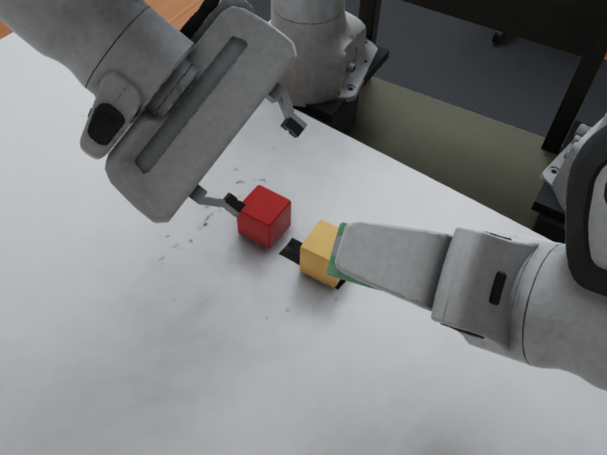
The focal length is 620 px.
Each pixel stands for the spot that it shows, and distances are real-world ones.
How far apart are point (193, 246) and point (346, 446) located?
292 millimetres

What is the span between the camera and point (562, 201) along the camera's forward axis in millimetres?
862

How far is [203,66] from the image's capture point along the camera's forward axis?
20.76 inches

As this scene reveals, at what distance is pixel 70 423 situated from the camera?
599 mm

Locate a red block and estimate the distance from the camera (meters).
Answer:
(267,218), 0.702 meters

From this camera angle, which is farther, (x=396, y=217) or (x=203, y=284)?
(x=396, y=217)

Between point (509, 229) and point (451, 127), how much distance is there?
41.2cm

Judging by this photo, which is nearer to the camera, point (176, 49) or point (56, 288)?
point (176, 49)

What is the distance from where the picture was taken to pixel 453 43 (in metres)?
2.304

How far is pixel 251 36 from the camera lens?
53.5 centimetres

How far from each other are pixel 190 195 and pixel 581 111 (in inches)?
74.29

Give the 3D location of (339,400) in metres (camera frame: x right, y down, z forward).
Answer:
(0.036, 0.173, 0.620)

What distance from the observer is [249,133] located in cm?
85.8

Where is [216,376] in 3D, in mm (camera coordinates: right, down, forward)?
(-89, 152, 633)

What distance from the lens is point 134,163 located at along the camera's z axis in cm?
52.2

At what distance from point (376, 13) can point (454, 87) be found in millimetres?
1128

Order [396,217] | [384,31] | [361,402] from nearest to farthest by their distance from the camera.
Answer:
[361,402]
[396,217]
[384,31]

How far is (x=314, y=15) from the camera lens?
88.0 cm
